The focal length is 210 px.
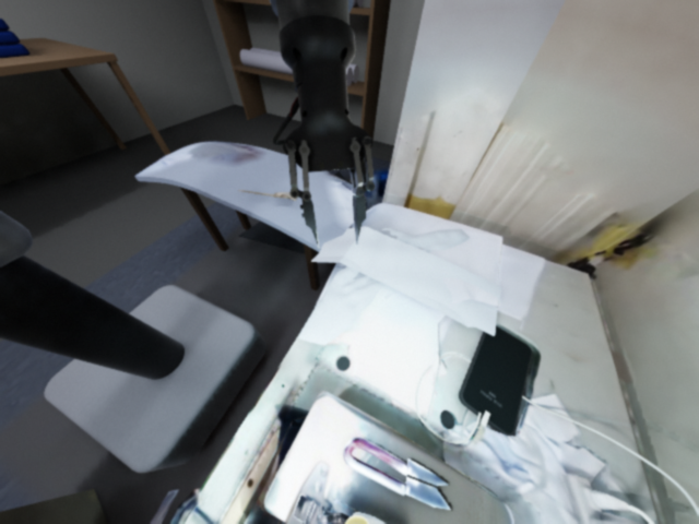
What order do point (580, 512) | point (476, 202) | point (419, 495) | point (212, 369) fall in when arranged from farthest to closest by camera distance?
1. point (212, 369)
2. point (476, 202)
3. point (580, 512)
4. point (419, 495)

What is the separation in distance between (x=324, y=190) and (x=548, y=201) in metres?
0.744

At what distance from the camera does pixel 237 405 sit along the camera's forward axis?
88.9 cm

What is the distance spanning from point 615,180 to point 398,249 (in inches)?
20.34

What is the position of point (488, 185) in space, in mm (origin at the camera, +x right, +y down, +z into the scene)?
(406, -224, 617)

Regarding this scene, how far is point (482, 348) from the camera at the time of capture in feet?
1.241

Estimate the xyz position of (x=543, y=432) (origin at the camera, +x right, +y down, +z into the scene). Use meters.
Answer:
(0.285, 0.251, 0.311)

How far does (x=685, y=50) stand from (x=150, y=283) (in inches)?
77.63

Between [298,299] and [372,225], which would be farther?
[298,299]

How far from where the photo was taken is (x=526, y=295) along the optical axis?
46.3 centimetres

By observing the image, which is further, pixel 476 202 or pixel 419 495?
pixel 476 202

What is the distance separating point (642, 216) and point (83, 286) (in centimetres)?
230.9

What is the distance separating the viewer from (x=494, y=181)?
0.605 metres

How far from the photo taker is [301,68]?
0.187 metres

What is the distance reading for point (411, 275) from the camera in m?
0.454

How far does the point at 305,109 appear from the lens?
0.201 metres

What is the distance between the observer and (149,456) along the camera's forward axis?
0.602 meters
